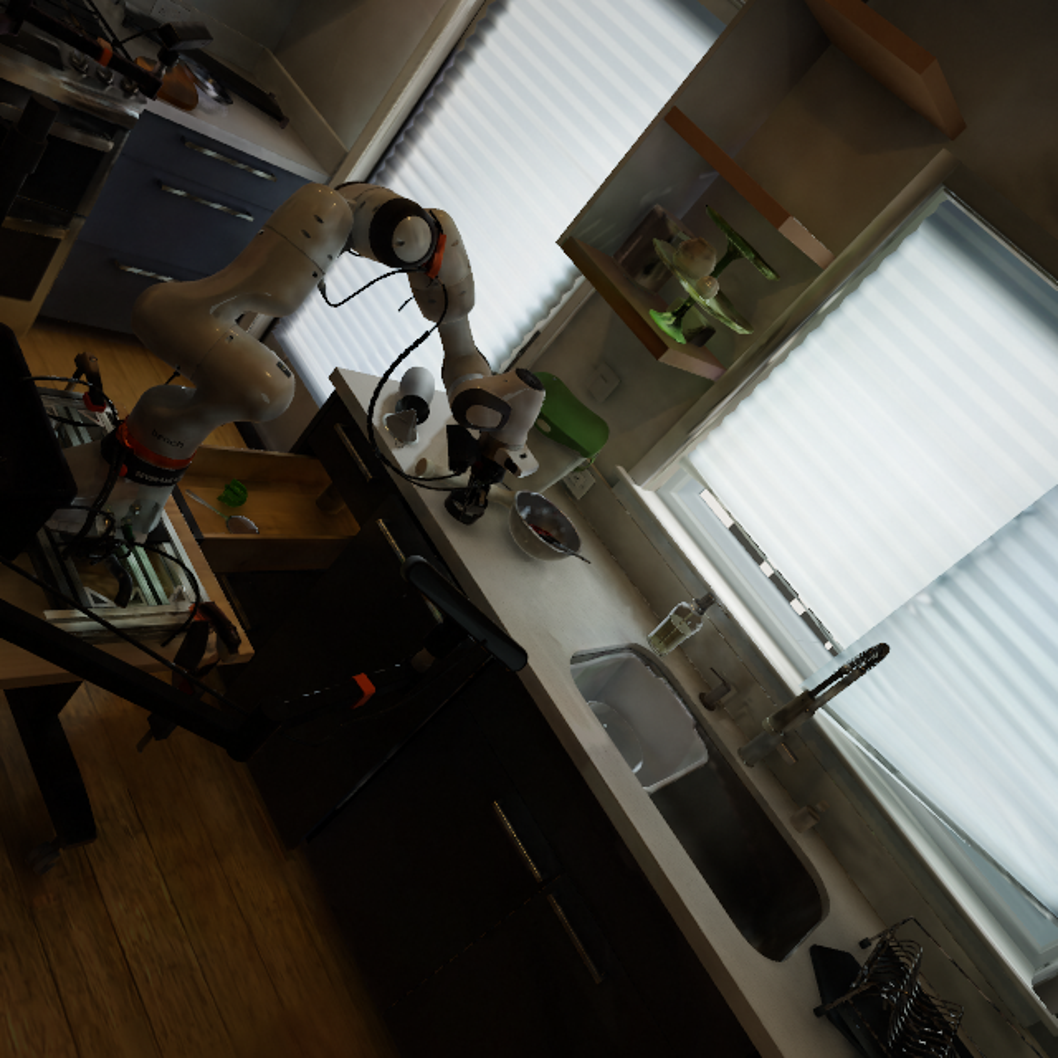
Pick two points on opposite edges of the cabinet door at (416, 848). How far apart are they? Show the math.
True size: about 40.6 cm
Edge pixels: (367, 785), (483, 935)
Apparent size = sqrt((483 - 367)^2 + (935 - 785)^2) = 190 px
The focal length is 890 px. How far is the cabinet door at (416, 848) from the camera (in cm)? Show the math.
Distance from the camera = focal length * true size / apparent size = 890 * 40.6 / 190 = 190.2 cm
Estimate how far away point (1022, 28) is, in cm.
180.9
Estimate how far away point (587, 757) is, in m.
1.61
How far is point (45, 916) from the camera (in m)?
1.71
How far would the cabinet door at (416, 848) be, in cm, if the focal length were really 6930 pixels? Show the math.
Distance from the camera = focal length * true size / apparent size = 6930 * 40.6 / 190 = 1480.8 cm
